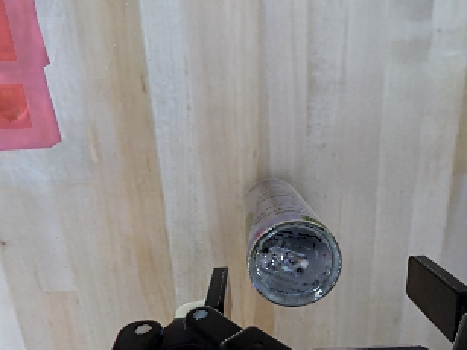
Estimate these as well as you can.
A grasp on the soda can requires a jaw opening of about 5.0 centimetres.
